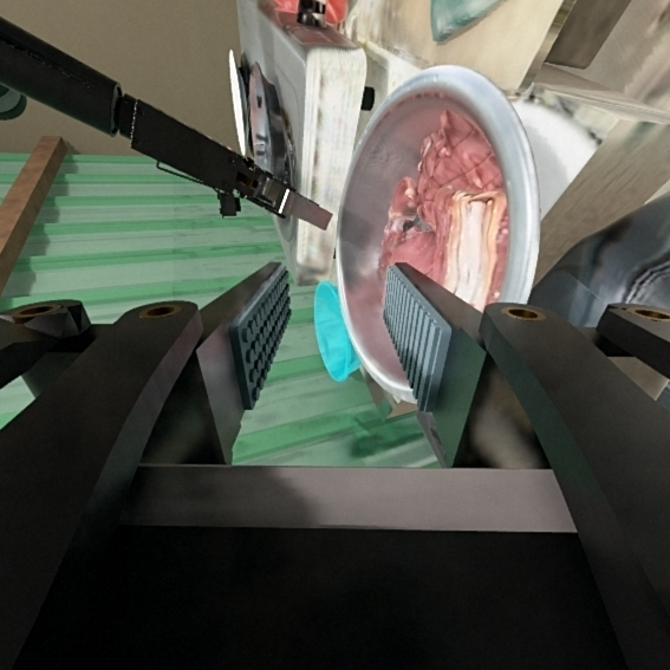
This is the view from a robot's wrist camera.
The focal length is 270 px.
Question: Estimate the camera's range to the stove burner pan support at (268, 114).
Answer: 17.7 inches

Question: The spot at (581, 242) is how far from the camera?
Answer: 8.2 inches

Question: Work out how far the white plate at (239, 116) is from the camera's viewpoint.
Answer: 33.4 inches

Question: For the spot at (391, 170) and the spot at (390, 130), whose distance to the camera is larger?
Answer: The spot at (391, 170)

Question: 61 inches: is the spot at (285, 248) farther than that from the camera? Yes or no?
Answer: No

